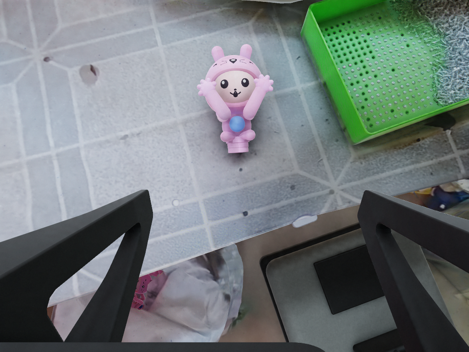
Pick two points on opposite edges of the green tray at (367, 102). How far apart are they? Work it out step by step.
Real size ≈ 13.0 cm
Opposite edges: (321, 84), (425, 38)
Apparent size = √((425 - 321)² + (84 - 38)²) = 114 px
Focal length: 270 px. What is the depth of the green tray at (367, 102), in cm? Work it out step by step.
Depth = focal length × real size / apparent size = 270 × 13.0 / 114 = 30.8 cm
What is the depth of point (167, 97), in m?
0.296
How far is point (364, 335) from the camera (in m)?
0.750
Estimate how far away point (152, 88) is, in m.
0.298
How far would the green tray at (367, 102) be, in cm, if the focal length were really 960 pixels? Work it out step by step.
Depth = focal length × real size / apparent size = 960 × 13.0 / 114 = 109.5 cm
